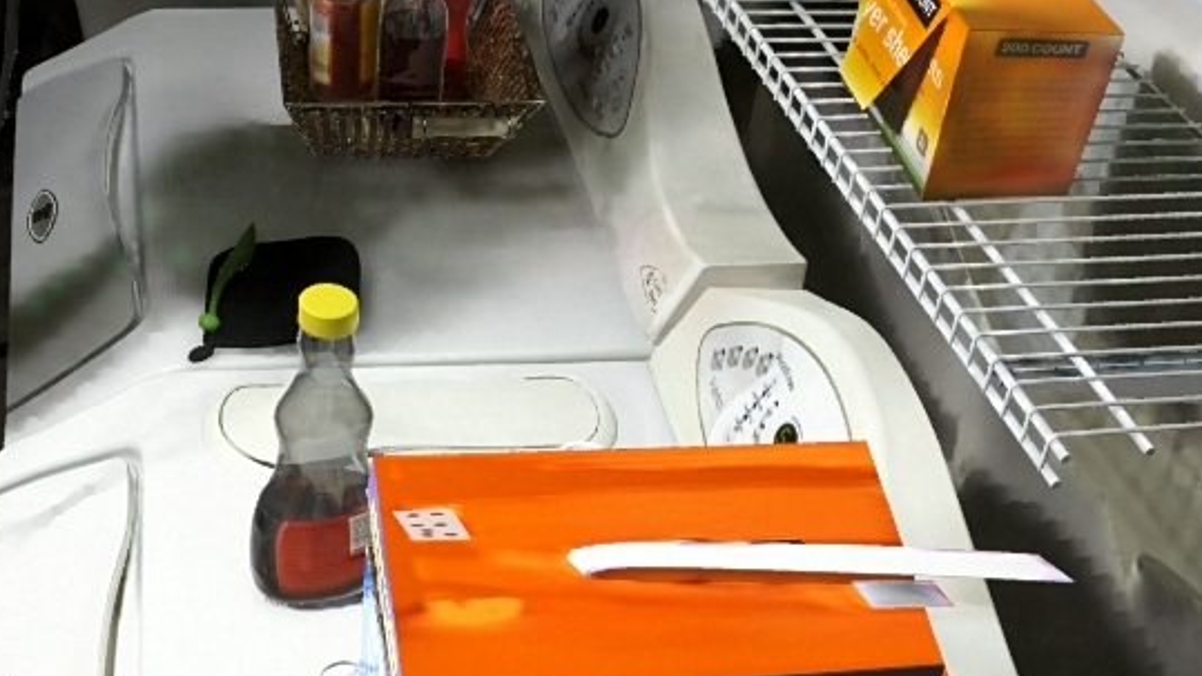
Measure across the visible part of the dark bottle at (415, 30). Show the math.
Physical size ≈ 6.8 cm
Edges: (379, 28), (447, 32)
Size in pixels = √((447 − 379)² + (32 − 28)²) = 68 px
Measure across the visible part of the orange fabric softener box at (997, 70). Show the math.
Physical size ≈ 18.3 cm
Edges: (852, 30), (1103, 100)
Size in pixels = √((1103 − 852)² + (100 − 30)²) = 261 px
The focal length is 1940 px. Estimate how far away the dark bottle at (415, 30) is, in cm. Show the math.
Depth = focal length × physical size ÷ size in pixels = 1940 × 6.8 ÷ 68 = 194.0 cm
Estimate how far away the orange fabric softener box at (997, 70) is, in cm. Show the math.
Depth = focal length × physical size ÷ size in pixels = 1940 × 18.3 ÷ 261 = 136.0 cm
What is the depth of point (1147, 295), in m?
1.58
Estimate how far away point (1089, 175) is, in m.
1.66
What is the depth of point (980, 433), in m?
1.89
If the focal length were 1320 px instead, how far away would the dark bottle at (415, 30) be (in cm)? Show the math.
Depth = focal length × physical size ÷ size in pixels = 1320 × 6.8 ÷ 68 = 132.0 cm
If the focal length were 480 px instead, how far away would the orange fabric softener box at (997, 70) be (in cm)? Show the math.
Depth = focal length × physical size ÷ size in pixels = 480 × 18.3 ÷ 261 = 33.7 cm
